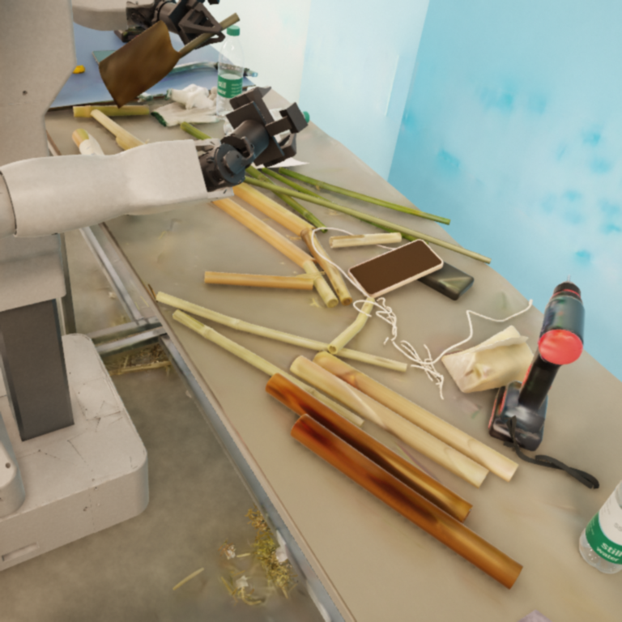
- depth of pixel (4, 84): 1.01 m.
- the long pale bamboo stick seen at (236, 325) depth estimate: 1.08 m.
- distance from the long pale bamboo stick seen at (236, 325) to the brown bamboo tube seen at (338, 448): 0.29 m.
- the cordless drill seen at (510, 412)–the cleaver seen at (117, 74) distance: 1.00 m.
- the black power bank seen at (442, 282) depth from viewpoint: 1.23 m.
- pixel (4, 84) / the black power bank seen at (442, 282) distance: 0.80 m.
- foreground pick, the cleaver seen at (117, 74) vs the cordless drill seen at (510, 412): The cordless drill.
